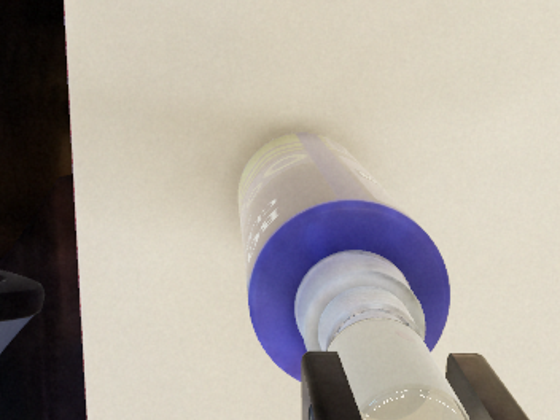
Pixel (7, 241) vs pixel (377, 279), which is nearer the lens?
pixel (377, 279)
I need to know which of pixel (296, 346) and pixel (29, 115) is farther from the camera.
pixel (29, 115)
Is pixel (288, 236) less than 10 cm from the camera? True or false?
false
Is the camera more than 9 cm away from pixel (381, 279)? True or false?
true
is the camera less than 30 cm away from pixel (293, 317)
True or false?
true
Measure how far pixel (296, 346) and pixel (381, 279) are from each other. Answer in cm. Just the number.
3.4
